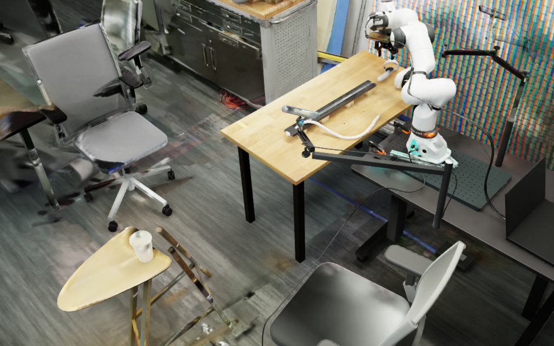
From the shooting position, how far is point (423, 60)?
2.721 meters

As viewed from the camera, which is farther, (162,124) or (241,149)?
(162,124)

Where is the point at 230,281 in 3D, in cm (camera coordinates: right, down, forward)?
(-26.7, 62.8, 335.6)

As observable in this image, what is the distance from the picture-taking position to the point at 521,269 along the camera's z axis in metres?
3.333

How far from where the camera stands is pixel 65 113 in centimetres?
355.7

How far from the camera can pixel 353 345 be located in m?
2.379

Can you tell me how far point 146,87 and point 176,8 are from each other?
0.729 metres

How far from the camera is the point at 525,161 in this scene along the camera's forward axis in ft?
9.628

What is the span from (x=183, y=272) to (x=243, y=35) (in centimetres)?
177.7

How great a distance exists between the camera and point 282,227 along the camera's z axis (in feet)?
11.990

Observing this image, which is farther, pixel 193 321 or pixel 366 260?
pixel 366 260

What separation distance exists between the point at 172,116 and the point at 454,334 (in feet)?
8.775

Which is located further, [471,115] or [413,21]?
[471,115]

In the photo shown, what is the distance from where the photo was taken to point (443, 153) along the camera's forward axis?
2.880 meters

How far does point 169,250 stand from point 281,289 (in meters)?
0.908

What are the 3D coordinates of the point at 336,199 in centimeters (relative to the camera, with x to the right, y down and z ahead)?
(39.3, 17.2, 382.5)

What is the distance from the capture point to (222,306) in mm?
3230
